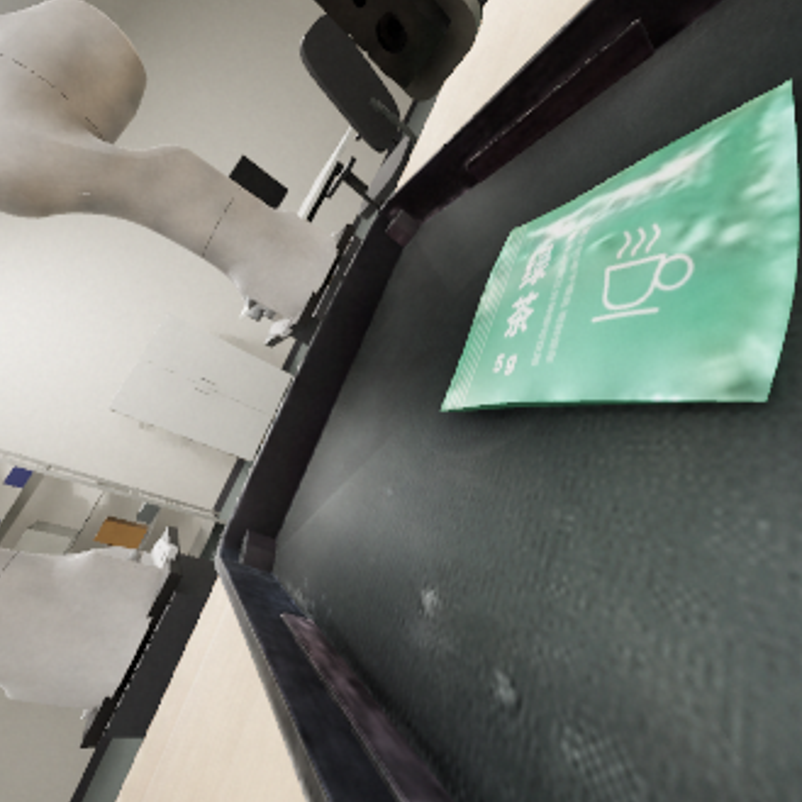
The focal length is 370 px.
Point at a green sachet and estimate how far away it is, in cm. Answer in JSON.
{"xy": [676, 296], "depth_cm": 9.5}
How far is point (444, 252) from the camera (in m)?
0.24
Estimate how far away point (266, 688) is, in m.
0.11
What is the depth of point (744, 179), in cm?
9.5
